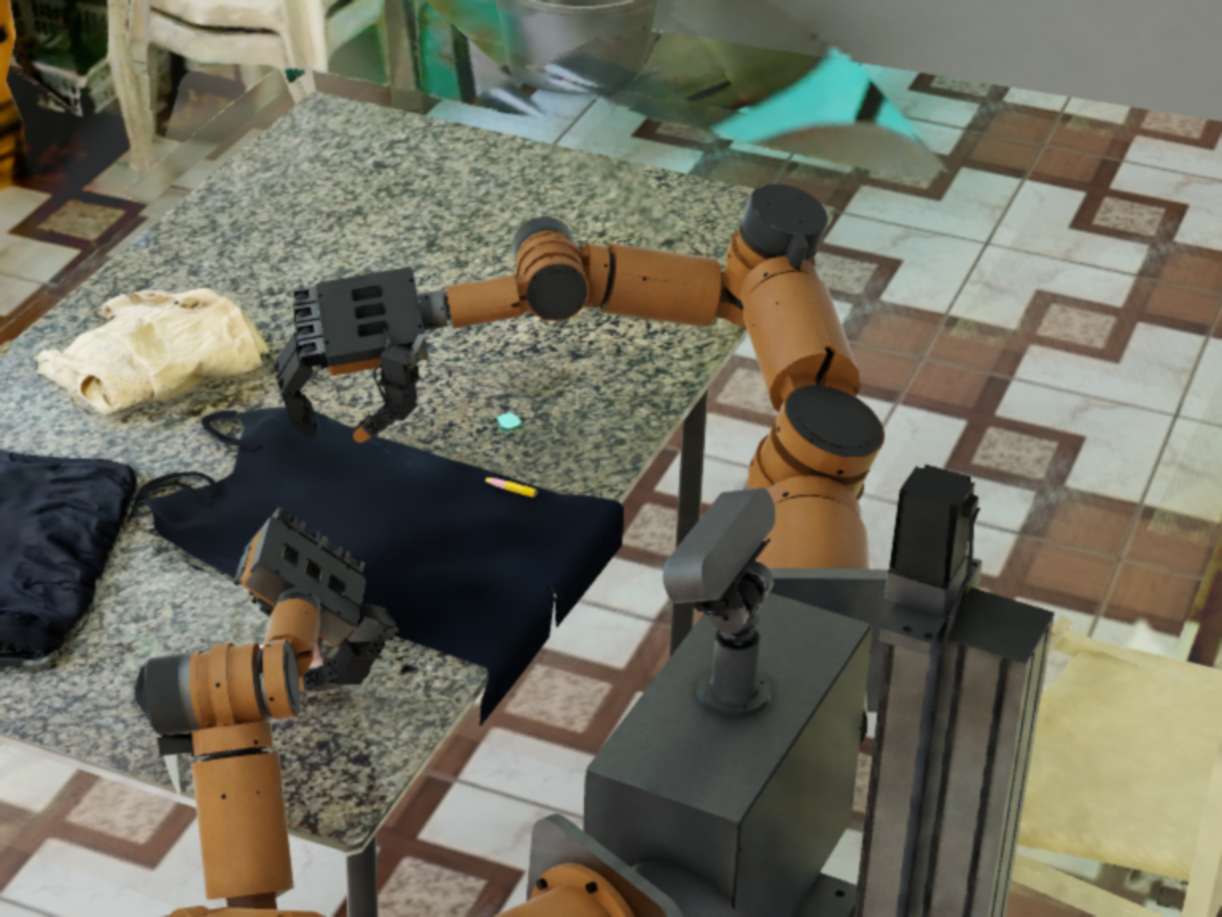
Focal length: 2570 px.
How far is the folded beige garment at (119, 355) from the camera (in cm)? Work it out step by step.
Actual size: about 26.4 cm
Opposite edges: (50, 380), (244, 312)
Size in pixels = sqrt((244 - 50)^2 + (380 - 312)^2) = 206 px
Depth = focal length * actual size / size in pixels = 2570 * 26.4 / 206 = 329.4 cm
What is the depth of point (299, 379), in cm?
301.2
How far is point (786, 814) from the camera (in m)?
2.48
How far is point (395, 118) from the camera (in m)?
3.98
